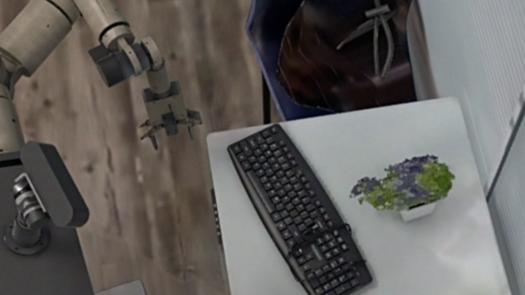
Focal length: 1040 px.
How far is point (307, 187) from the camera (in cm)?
235.7
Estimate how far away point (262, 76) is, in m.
2.998
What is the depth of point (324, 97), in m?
2.829
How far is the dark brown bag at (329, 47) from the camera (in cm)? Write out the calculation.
Actual size ≈ 34.7 cm
Edge pixels: (279, 57), (397, 36)
Apparent size = √((397 − 279)² + (57 − 36)²) = 120 px
Distance = focal length × actual size / apparent size = 1040 × 34.7 / 120 = 300.7 cm
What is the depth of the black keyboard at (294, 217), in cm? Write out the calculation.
Actual size ≈ 16.0 cm
Edge pixels: (268, 233), (329, 196)
Apparent size = √((329 − 268)² + (233 − 196)²) = 71 px
Distance = focal length × actual size / apparent size = 1040 × 16.0 / 71 = 234.4 cm
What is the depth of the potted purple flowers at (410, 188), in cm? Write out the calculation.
Actual size ≈ 18.9 cm
Edge pixels: (371, 203), (451, 173)
Apparent size = √((451 − 371)² + (203 − 173)²) = 85 px
Distance = focal length × actual size / apparent size = 1040 × 18.9 / 85 = 231.2 cm
